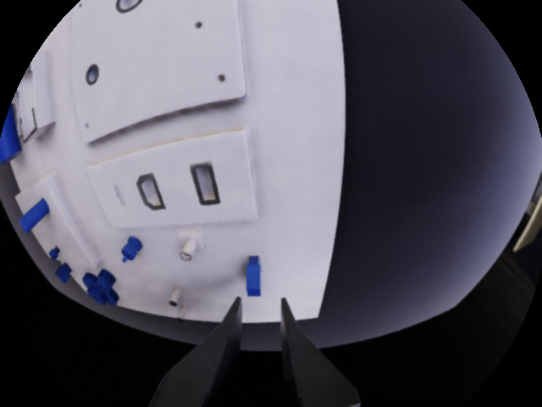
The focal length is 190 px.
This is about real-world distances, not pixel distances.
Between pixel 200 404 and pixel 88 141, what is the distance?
14.5 cm

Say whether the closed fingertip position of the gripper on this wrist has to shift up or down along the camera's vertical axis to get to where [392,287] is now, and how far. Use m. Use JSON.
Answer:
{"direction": "down", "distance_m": 0.039}

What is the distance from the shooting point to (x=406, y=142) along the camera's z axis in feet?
0.33

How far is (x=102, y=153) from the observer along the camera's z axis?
90mm

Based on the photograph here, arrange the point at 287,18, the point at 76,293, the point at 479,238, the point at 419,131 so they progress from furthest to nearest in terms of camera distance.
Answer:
the point at 76,293, the point at 479,238, the point at 419,131, the point at 287,18

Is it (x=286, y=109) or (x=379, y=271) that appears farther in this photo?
(x=379, y=271)

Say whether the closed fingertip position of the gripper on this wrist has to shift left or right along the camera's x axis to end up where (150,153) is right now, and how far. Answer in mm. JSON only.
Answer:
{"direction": "left", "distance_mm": 57}

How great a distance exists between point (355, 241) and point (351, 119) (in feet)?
0.30

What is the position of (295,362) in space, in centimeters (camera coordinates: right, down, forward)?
(1.0, 6.6, 6.0)

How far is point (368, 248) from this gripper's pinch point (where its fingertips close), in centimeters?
9.9

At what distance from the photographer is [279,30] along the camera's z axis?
6.4 centimetres

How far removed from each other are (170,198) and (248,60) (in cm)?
8.4

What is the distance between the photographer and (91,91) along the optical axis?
0.201 ft

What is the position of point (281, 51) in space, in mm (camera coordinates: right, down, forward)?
(5, -71, 70)

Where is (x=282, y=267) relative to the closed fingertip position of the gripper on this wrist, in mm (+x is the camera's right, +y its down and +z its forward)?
(15, -16, 31)

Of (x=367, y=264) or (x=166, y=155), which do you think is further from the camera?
(x=367, y=264)

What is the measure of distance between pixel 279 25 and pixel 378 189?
0.376ft

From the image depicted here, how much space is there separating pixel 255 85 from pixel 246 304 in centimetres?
18.6

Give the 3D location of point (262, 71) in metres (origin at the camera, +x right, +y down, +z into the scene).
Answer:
(-0.004, -0.062, 0.075)

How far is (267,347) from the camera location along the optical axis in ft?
0.91

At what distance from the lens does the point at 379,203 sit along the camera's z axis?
0.12 m

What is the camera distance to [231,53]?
6.3 cm

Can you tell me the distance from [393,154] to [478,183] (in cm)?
13.8

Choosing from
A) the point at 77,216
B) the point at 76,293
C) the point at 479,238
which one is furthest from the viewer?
the point at 76,293

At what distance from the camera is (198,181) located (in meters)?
0.10

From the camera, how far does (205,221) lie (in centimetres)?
10.8
